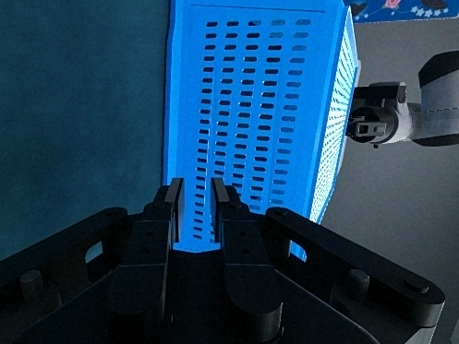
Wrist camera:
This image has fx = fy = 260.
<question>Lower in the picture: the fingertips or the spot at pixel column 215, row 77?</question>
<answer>In the picture, the fingertips appear lower than the spot at pixel column 215, row 77.</answer>
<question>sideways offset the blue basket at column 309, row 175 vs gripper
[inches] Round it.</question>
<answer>For the blue basket at column 309, row 175: 3 in to the right.</answer>
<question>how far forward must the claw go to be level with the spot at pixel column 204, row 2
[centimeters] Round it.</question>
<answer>6 cm from the fingertips.</answer>
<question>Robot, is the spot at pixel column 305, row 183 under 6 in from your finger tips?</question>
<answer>yep</answer>
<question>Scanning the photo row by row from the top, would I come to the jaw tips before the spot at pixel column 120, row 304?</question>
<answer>Yep.</answer>
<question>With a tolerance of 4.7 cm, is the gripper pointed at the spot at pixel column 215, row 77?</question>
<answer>nope</answer>
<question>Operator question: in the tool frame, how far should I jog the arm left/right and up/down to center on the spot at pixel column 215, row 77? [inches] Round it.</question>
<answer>The in-plane displacement from the gripper axis to the spot at pixel column 215, row 77 amounts to 1 in to the right and 3 in up.</answer>
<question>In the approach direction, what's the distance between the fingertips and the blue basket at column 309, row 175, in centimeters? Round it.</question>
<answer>Estimated 3 cm.</answer>
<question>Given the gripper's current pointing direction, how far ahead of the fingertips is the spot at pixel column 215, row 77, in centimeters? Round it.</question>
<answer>I'd say 5 cm.</answer>
